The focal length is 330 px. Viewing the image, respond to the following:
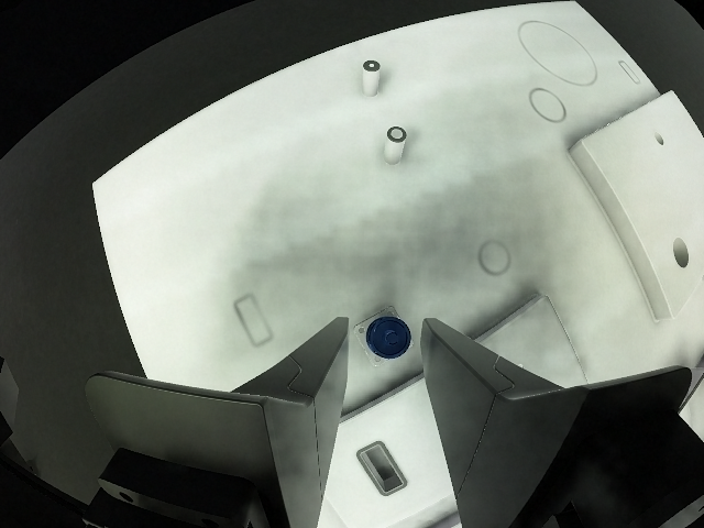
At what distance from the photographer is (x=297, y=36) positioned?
0.166m

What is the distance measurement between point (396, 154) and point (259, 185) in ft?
0.198

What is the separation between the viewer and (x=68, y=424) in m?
0.121

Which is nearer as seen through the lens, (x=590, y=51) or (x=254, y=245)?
(x=254, y=245)

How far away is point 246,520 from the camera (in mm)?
32

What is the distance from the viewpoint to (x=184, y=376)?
0.402 feet

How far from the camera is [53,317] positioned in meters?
0.133

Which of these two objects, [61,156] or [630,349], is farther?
[61,156]

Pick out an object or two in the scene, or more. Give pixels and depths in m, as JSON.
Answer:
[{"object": "dark blue round knob", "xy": [394, 337], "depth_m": 0.094}]

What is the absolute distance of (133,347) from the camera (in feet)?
0.429

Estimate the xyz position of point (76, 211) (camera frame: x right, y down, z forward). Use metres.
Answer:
(-0.160, -0.030, 0.145)

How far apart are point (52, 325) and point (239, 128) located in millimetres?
153

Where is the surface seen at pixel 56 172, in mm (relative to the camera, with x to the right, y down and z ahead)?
(-193, -60, 152)

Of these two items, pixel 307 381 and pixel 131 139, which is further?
pixel 131 139

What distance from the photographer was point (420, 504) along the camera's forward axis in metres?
0.104

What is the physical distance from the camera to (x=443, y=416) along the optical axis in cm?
8.0

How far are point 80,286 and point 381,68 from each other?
197 millimetres

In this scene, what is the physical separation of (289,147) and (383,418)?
11.9cm
